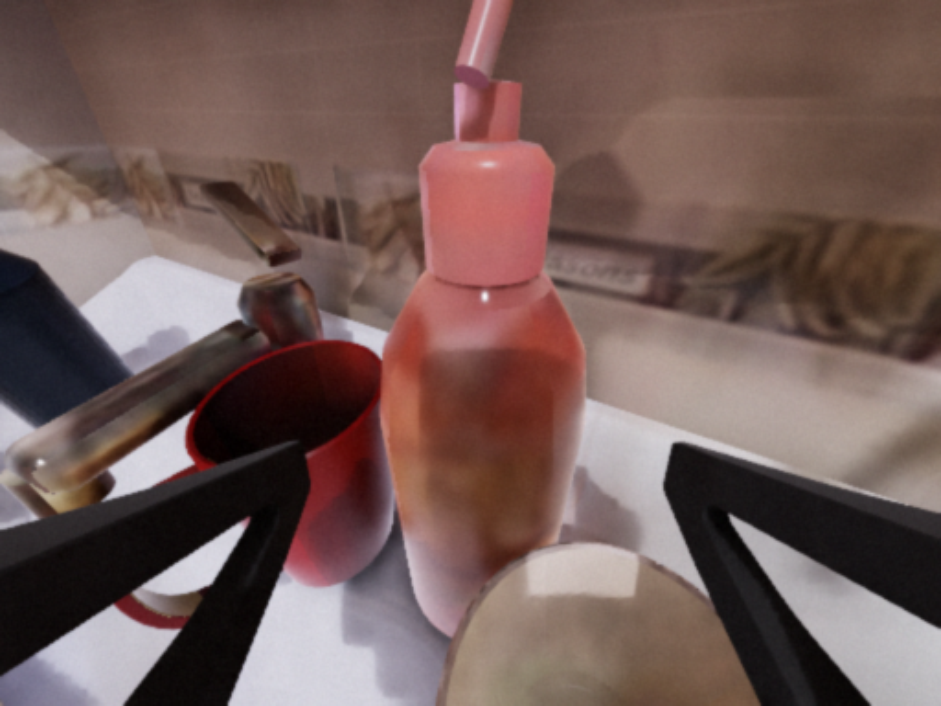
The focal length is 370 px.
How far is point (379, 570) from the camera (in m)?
0.188
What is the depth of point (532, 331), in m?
0.088
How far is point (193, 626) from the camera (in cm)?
6.3
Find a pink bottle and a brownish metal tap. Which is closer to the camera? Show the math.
Pink bottle: pixel (506, 375), depth ≈ 8.6 cm
Brownish metal tap: pixel (81, 477), depth ≈ 12.8 cm
Compare the depths: 8.6 < 12.8
Closer to the camera: pink bottle
